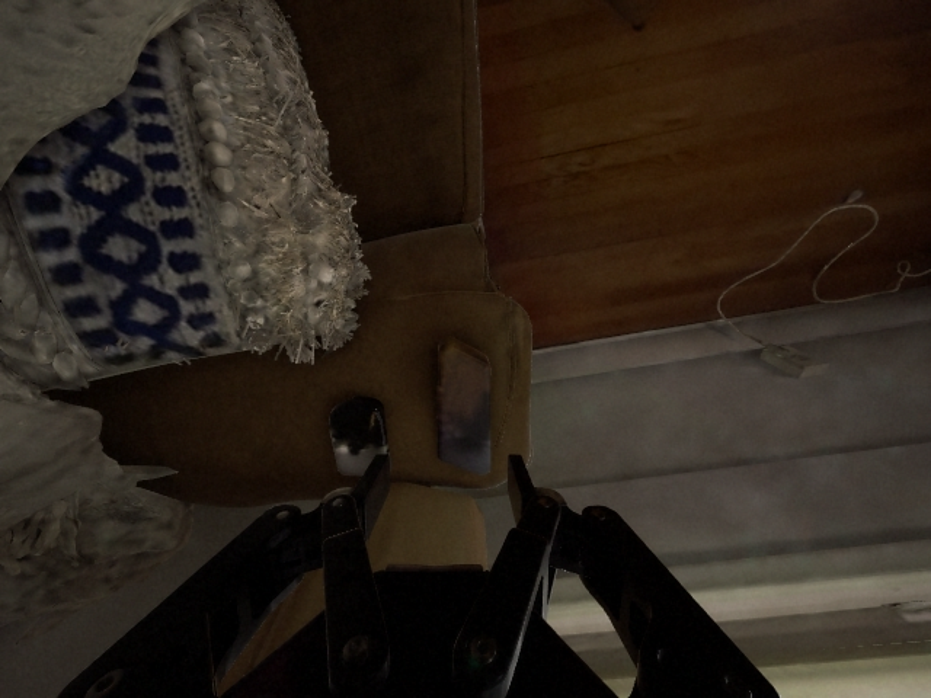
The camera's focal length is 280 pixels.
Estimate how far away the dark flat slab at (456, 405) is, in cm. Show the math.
Physical size ~ 4.3 cm
Endpoints: (438, 405), (490, 405)
Size in the image = 490 - 438 = 52 px
Depth = focal length * physical size / size in the image = 280 * 4.3 / 52 = 23.2 cm
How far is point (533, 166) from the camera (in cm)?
78.2
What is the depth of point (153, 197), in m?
0.19
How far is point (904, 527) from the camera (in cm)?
33.9
